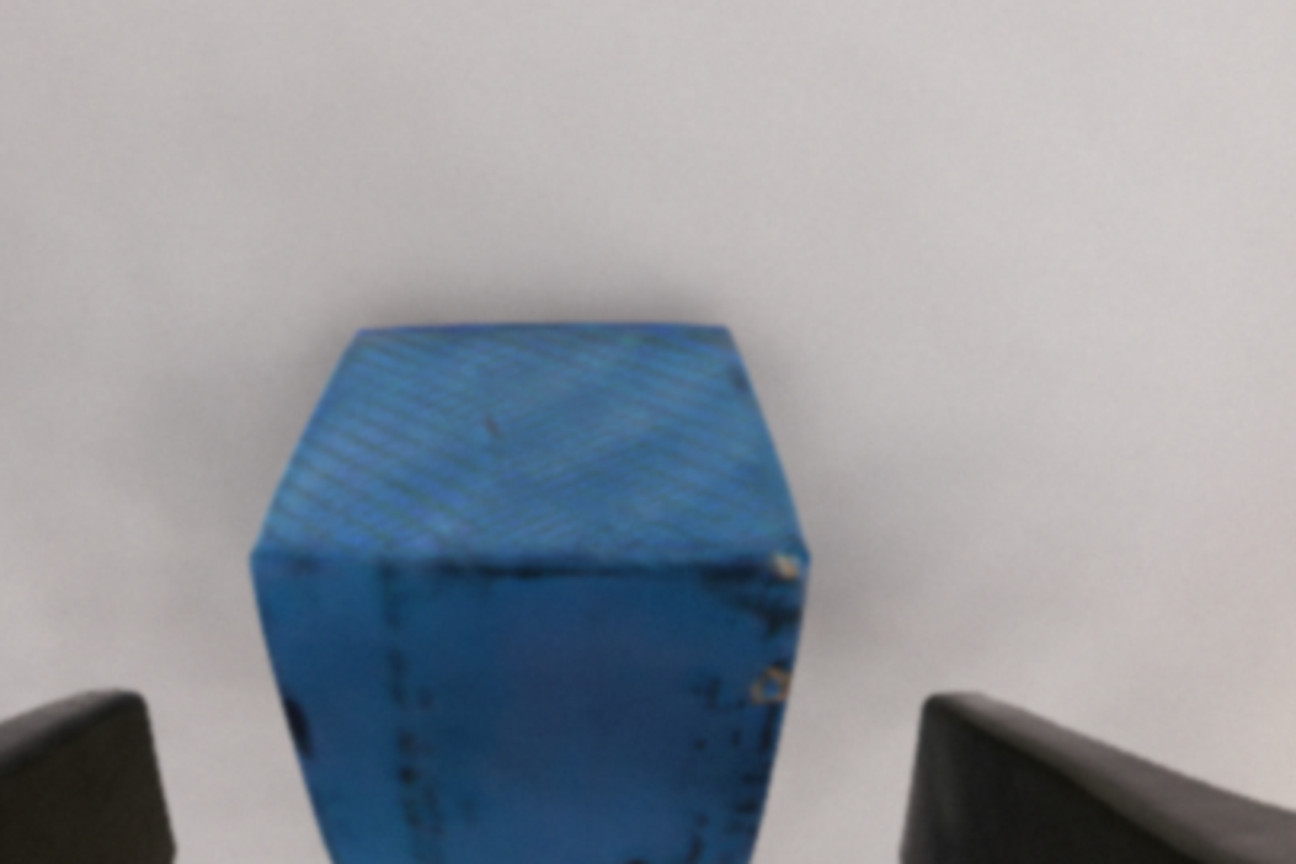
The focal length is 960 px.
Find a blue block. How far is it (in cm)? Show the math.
Position in the image: (456, 561)
Endpoints: (256, 608), (802, 608)
Size in the image = 802 - 256 = 546 px
Physical size ≈ 4.8 cm
Distance from the camera = focal length × physical size / size in the image = 960 × 4.8 / 546 = 8.4 cm
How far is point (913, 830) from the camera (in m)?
0.089
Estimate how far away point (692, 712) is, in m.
0.089
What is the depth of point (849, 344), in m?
0.122
